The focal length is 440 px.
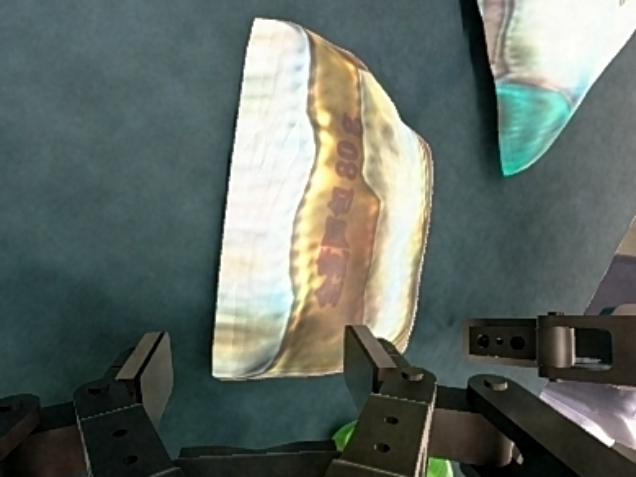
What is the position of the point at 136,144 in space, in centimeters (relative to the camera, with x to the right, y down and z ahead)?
(-6.6, -3.2, 15.6)

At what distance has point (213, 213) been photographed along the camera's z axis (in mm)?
177

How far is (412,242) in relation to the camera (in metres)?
0.21

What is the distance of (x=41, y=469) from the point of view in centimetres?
8.9

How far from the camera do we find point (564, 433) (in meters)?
0.09

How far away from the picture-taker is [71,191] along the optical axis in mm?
143

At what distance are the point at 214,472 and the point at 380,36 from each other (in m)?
0.20

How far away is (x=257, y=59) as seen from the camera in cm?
17.5

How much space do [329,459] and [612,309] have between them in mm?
161

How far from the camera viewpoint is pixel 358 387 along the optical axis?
0.13 m

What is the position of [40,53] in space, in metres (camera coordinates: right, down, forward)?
(-0.087, -0.056, 0.135)

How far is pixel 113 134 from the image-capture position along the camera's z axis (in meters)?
0.15

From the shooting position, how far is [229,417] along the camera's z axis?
19.3cm

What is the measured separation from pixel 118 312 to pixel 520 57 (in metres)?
0.23

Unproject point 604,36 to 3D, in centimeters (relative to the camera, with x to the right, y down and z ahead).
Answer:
(14.2, -9.9, 25.3)

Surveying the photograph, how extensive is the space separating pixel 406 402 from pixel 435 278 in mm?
194

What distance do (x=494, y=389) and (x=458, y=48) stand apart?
0.675 ft

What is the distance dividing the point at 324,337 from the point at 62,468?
0.12 metres
